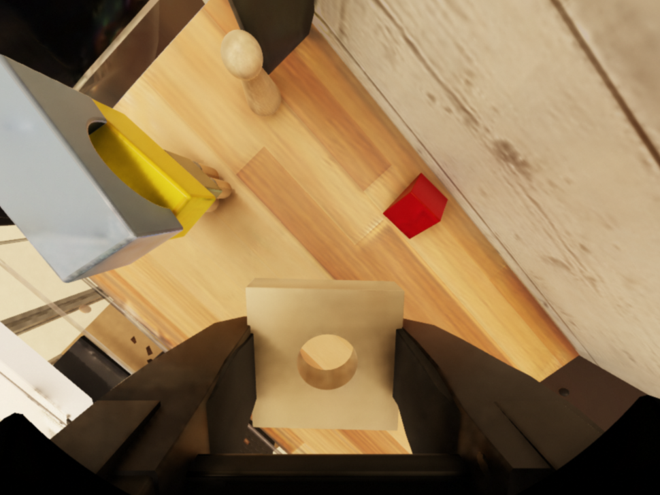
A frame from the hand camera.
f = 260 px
[request] 20 cm: is the bare wooden pawn seen at (235, 57) farther than that from the camera?
[reply] No.
[request] how far the arch block seen at (48, 132) from the bare wooden pawn seen at (235, 57)
Give it in cm.
[reply] 8.4
[request] which of the red block seen at (414, 202) and the natural wood block seen at (324, 312) does the camera see from farther away
[reply] red block
[request] Give the depth of the spot at (298, 294) relative to the camera. Give it in cm.
[reply] 6.8
[request] farther from camera: the spot at (434, 397) or the arch block seen at (48, 132)?
[reply] arch block seen at (48, 132)
[request] How far away does the spot at (9, 201) sit from the point where this was shot? Give it in cm.
[reply] 7.4
